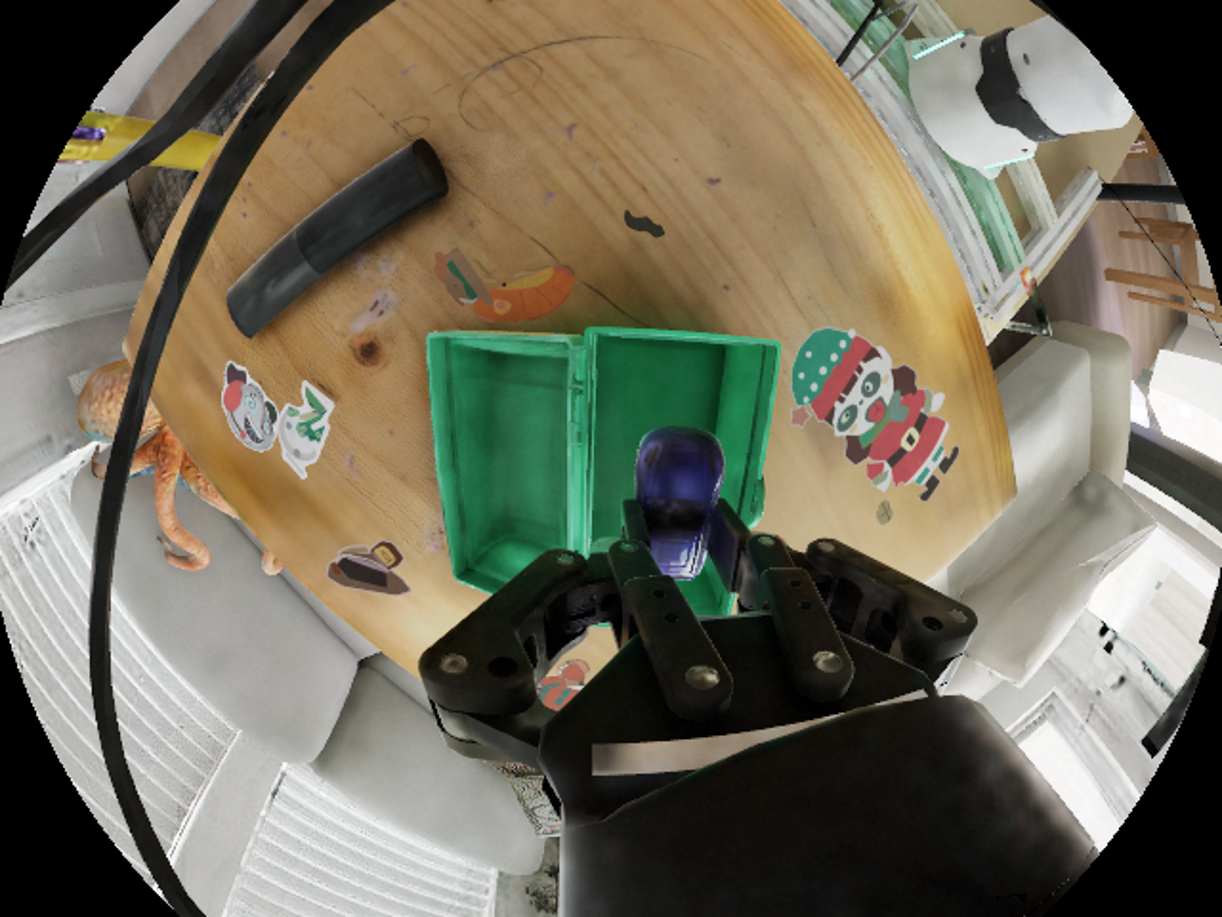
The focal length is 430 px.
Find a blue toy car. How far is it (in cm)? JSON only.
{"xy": [682, 511], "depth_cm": 15.5}
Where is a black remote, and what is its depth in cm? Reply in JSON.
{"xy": [352, 220], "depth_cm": 16.6}
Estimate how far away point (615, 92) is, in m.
0.16
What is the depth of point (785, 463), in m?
0.24
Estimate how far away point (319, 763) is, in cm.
71.6
